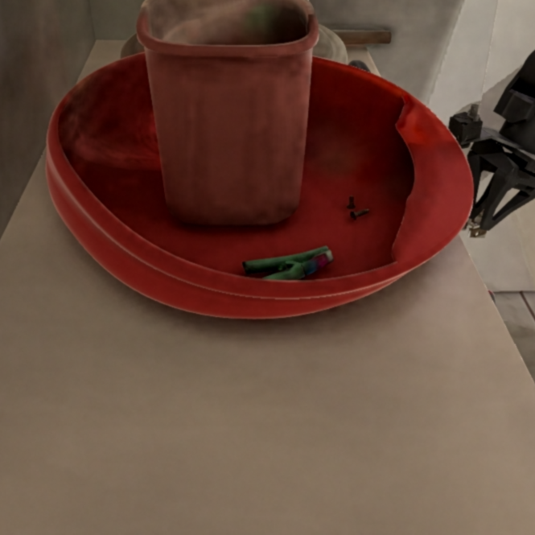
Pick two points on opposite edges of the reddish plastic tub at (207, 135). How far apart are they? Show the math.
Real size ~ 11.4 cm
Edges: (153, 107), (307, 107)
Size in pixels = 307 - 153 = 154 px
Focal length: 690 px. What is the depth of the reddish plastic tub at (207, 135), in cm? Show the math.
Distance = focal length * real size / size in pixels = 690 * 11.4 / 154 = 51.1 cm
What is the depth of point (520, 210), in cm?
126.1
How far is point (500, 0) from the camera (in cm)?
113.2
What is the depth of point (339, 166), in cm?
60.0
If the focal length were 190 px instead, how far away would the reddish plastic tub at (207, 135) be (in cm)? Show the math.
Distance = focal length * real size / size in pixels = 190 * 11.4 / 154 = 14.1 cm
